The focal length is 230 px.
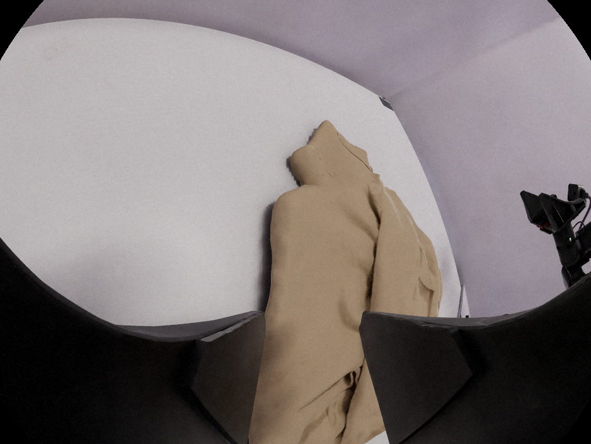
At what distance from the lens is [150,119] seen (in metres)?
0.135

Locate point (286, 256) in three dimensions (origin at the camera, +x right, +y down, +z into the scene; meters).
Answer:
(-0.006, 0.022, 0.150)

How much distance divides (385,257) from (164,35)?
0.314 m

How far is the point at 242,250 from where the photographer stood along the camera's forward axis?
0.521 ft

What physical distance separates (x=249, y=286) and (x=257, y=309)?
0.017m

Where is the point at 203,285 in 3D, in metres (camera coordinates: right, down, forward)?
(-0.056, 0.038, 0.132)

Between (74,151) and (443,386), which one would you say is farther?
(74,151)

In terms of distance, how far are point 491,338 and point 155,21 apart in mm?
322

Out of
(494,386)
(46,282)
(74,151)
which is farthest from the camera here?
(74,151)

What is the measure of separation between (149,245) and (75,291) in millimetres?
52

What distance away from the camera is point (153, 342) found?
22 mm

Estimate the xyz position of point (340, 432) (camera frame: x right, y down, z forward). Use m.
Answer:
(0.038, 0.174, 0.137)

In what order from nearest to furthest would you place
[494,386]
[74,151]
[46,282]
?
[494,386] → [46,282] → [74,151]

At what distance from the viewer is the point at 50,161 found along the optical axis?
8.0 cm

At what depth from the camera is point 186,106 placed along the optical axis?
0.159m

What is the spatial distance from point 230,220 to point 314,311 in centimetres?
8.7

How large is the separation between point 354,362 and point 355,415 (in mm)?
49

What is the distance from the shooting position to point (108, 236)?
100 mm

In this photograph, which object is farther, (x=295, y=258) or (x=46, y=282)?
(x=295, y=258)

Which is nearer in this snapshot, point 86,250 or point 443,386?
point 443,386

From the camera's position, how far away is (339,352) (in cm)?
15.6

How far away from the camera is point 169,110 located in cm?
14.7

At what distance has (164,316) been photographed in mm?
109
